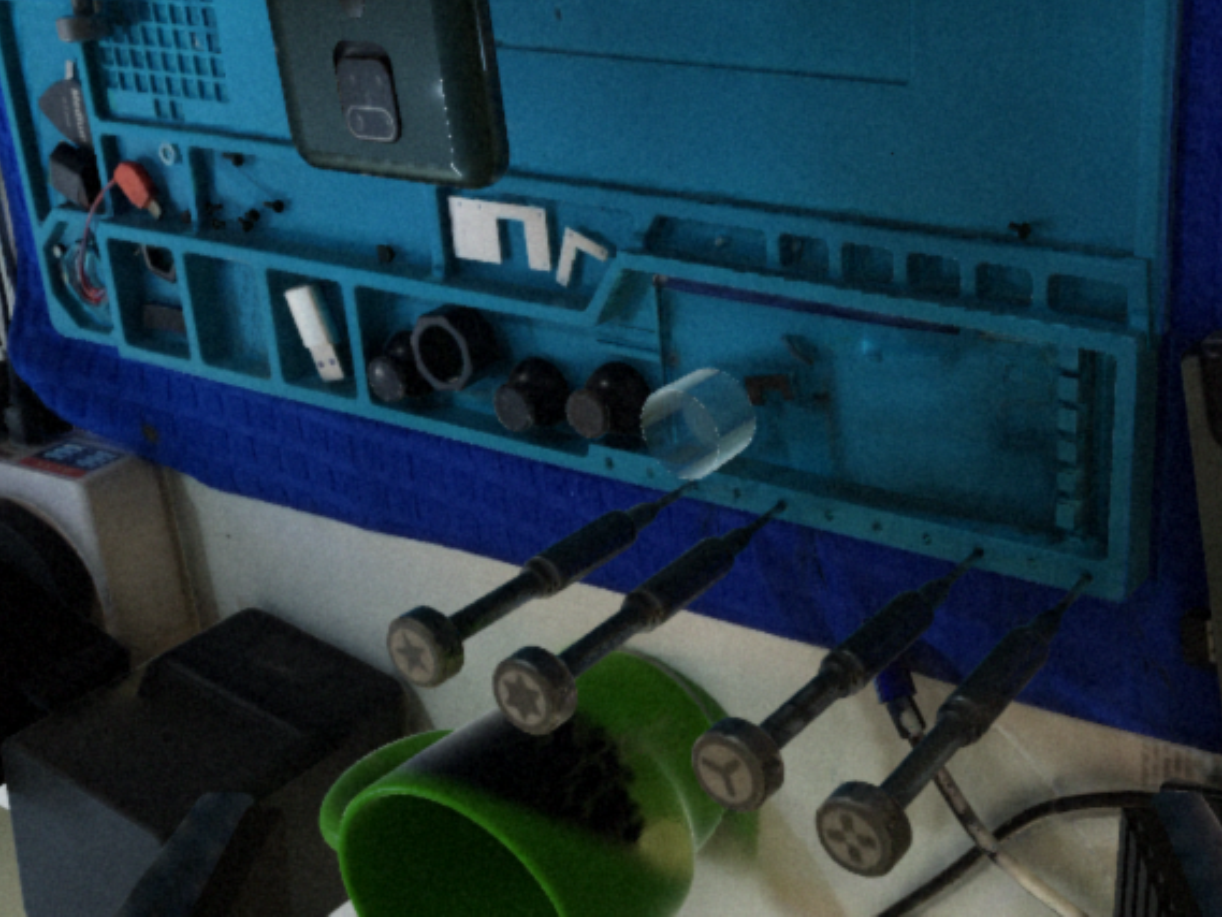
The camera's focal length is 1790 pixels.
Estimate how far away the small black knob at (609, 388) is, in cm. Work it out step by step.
Actual span ~ 2.1 cm
Edge pixels: (609, 361), (609, 433)
Span in pixels = 433 - 361 = 72 px
Depth = focal length * actual span / span in pixels = 1790 * 2.1 / 72 = 52.2 cm
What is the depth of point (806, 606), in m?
0.52
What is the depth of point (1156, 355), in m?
0.43
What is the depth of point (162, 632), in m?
0.69
